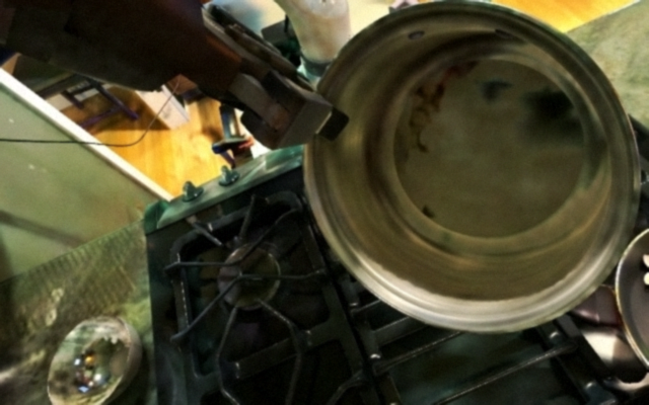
Depth order question: does the point at [346, 247] come after the stove knob seen at [188, 191] going away from the camera? Yes or no? -> no
Pick the nearer of the point at [480, 295] and the gas stove grate seen at [369, 341]. Tell me briefly. -> The point at [480, 295] is nearer the lens.
ok so the point at [125, 294] and the silver saucepan seen at [511, 154], which one is further away from the camera in this shot
Tell me briefly. -> The point at [125, 294], it's more distant.
Verify: the point at [479, 356] has smaller depth from the camera than the shiny bowl seen at [103, 340]. Yes or no? -> yes
What distance separates the point at [571, 271] from the camera? I need it in centimetres. Tell me briefly. -> Roughly 14.7 cm.
Estimate the camera's range to the point at [440, 305]. I need it in centimetres. Tell me briefly. -> I'd estimate 20.4 cm.
